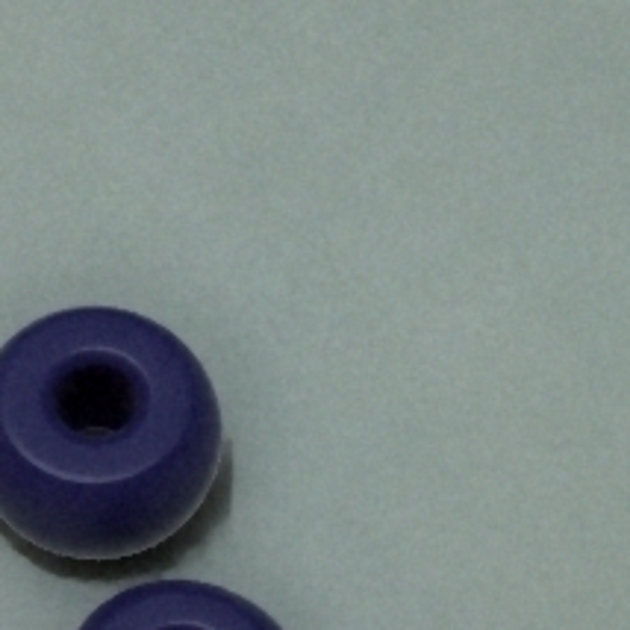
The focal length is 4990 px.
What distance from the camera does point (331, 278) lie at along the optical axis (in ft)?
2.05

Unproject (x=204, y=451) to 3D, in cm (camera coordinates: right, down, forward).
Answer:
(-1.3, 1.6, 59.5)

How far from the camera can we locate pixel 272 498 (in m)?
0.61

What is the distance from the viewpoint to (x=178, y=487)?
0.59 metres

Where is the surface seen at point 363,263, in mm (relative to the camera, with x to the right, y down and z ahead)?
(6, -6, 626)

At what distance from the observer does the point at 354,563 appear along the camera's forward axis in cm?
60.6

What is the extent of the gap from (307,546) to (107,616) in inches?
1.42

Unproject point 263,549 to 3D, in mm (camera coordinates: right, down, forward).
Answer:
(-6, 28, 606)

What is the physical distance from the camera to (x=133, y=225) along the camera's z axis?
0.63 m

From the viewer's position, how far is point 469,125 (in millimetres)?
637

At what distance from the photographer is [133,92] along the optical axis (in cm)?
63.7

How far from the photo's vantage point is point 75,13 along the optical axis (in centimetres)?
64.2

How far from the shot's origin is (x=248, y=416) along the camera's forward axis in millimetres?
615

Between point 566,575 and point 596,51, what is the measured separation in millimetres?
75
